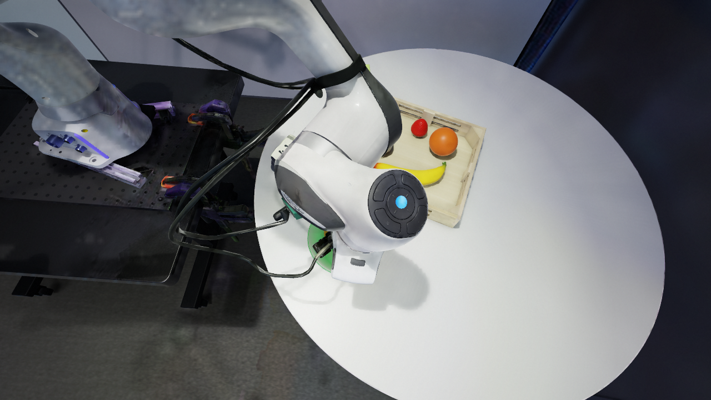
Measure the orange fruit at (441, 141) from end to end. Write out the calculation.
True size ≈ 7.1 cm
Edge pixels: (428, 141), (458, 141)
Size in pixels = 458 - 428 = 30 px
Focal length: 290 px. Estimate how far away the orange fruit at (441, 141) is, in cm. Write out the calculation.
Depth = focal length · true size / size in pixels = 290 · 7.1 / 30 = 68.6 cm
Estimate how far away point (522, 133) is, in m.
0.820
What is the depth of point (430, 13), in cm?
132.0
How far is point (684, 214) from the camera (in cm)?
79.5
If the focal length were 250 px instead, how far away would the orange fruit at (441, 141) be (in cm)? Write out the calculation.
Depth = focal length · true size / size in pixels = 250 · 7.1 / 30 = 59.2 cm
